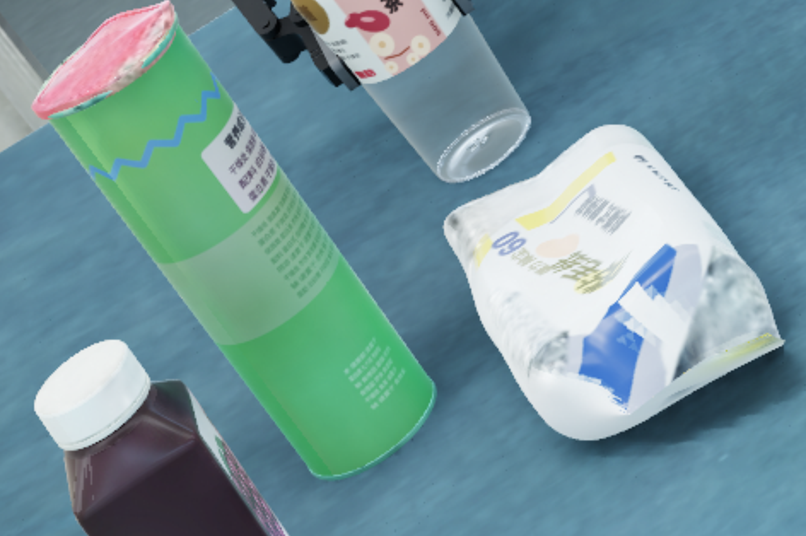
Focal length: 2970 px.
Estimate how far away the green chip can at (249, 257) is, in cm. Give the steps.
Actual size ~ 6.5 cm
Endpoints: (186, 305), (312, 212)
Size in pixels = sqrt((312 - 186)**2 + (305 - 212)**2) = 157 px
Depth = focal length * actual size / size in pixels = 2970 * 6.5 / 157 = 123.0 cm
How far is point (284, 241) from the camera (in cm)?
122.5
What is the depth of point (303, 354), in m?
1.24
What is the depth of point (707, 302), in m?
1.16
